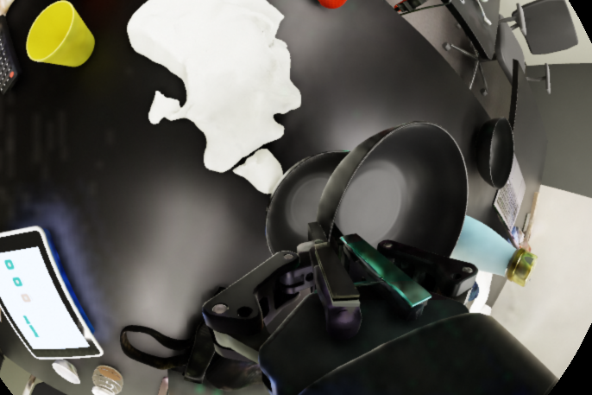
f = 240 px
left or right of the gripper, the white cloth at <187, 13>?
=> Hmm, left.
Tell me whether the yellow cup at <59, 38> sits left of the fingers.
=> Yes.
What's the hand-relative offset to the black strap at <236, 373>?
=> 0.101 m to the left, 0.312 m down and 0.083 m forward, relative to the hand.
Wrist camera view: which way, up or down, to aim the gripper at the yellow cup at <59, 38>?
=> Shift up, then it points at the yellow cup at <59, 38>.
Along the tool's pointing axis, how far past the tip is the white cloth at <187, 13>?
=> 0.102 m ahead.
Is the tablet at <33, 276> less than 1 m from where the fingers end?
=> Yes.
How much higher or lower than the tool line is the white cloth at <187, 13>, as seen by the wrist camera?
=> A correction of 0.229 m up.
